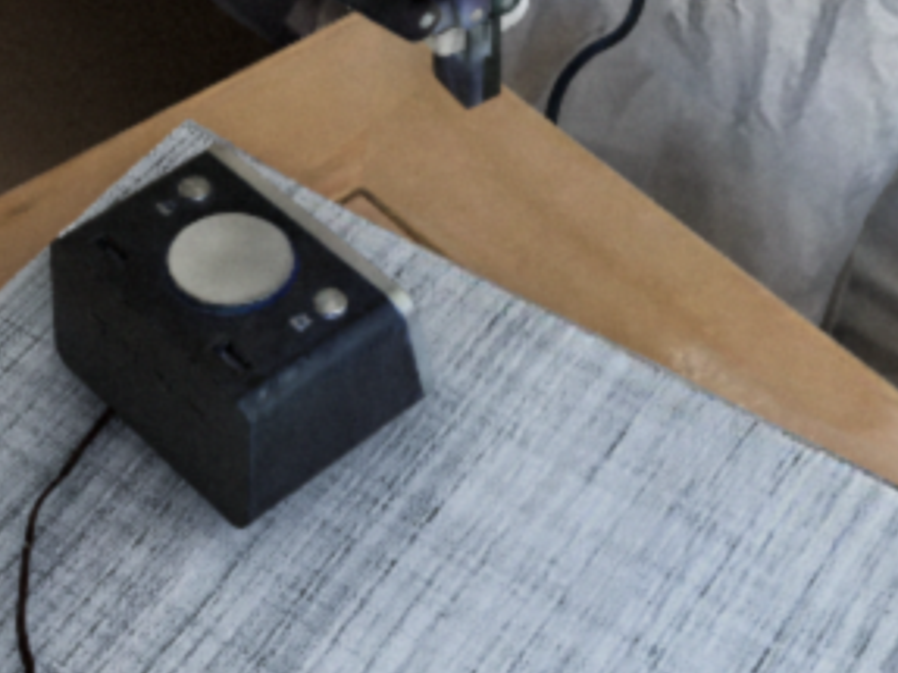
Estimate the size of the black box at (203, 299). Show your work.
Actual span ≈ 11.1 cm
Edge pixels: (107, 206), (358, 447)
Span in pixels = √((358 - 107)² + (447 - 206)²) = 348 px
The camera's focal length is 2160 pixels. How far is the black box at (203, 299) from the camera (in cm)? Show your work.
Depth = focal length · actual span / span in pixels = 2160 · 11.1 / 348 = 68.9 cm
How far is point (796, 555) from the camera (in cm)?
66.9
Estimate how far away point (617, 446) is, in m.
0.704
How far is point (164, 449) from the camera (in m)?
0.692
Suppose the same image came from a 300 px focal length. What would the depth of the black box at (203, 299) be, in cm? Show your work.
Depth = focal length · actual span / span in pixels = 300 · 11.1 / 348 = 9.6 cm
